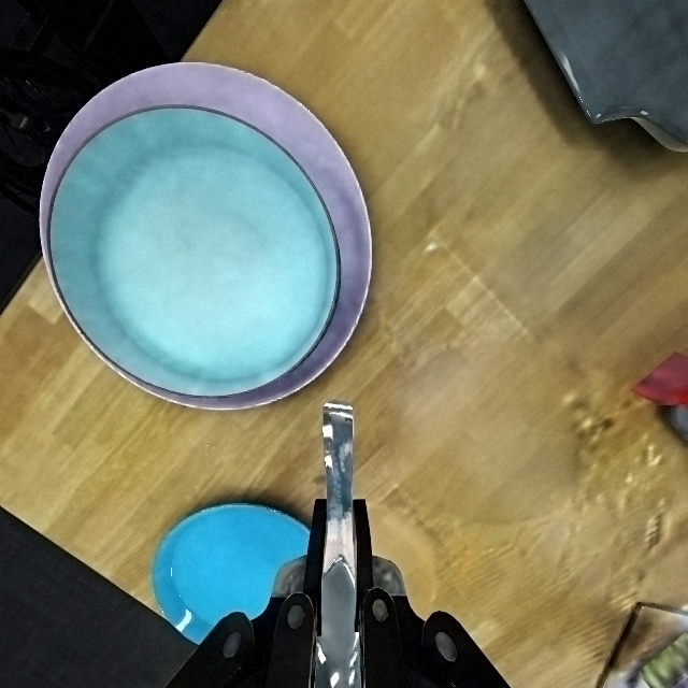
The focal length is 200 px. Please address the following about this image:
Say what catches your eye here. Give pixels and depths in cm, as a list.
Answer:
- coiled cable [61, 68]: 19.8 cm
- light blue plate [181, 231]: 14.8 cm

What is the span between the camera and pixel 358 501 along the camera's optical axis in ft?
0.354

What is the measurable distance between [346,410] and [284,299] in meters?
0.108

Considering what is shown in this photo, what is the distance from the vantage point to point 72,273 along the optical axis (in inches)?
5.37

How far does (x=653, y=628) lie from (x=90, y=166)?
25.68 inches

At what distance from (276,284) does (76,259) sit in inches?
5.20

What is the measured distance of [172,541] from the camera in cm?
19.5

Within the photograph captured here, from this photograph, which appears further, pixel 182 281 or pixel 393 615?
pixel 182 281

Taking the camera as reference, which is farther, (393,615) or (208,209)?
(208,209)

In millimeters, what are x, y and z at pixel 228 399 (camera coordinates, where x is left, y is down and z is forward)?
(100, 48, 174)

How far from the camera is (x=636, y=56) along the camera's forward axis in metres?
0.135

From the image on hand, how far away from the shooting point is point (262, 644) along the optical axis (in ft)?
0.206

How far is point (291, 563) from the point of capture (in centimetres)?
8.3

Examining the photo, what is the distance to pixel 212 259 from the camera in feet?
0.497

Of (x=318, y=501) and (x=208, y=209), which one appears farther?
(x=208, y=209)

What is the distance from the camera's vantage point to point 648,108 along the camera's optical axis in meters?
0.140

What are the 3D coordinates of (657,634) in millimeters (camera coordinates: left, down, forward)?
(-339, 315, 218)

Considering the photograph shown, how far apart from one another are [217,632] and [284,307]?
0.501 ft
